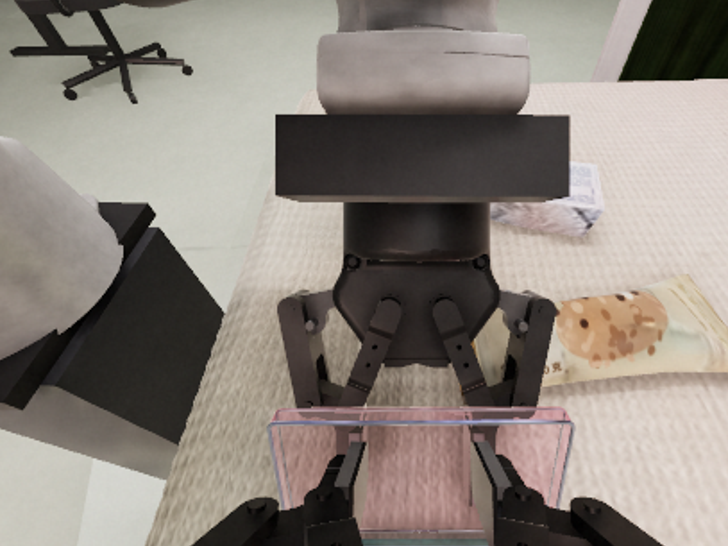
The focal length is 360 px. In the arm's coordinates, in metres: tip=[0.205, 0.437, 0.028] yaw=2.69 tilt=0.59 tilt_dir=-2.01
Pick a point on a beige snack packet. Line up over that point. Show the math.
Beige snack packet: pixel (623, 332)
Where the gripper would land: (418, 482)
Offset right in the picture ≈ 0.127 m
Offset up in the picture ≈ 0.077 m
Picture right, in the arm's axes = (cos(yaw), sin(yaw)) = (cos(2.69), sin(2.69)) = (-0.900, 0.436)
Picture up, in the arm's axes = (-sin(yaw), cos(yaw)) = (-0.436, -0.900)
Move = offset right × picture right + offset up × picture up = 0.127 × (-0.900, 0.436) + 0.077 × (-0.436, -0.900) = (-0.148, -0.014) m
New position = tip + move = (0.205, 0.437) + (-0.148, -0.014) = (0.057, 0.423) m
Distance to move = √((-0.148)² + (-0.014)²) = 0.149 m
Lined up already (within 0.02 m)? 0.149 ≥ 0.02, so no
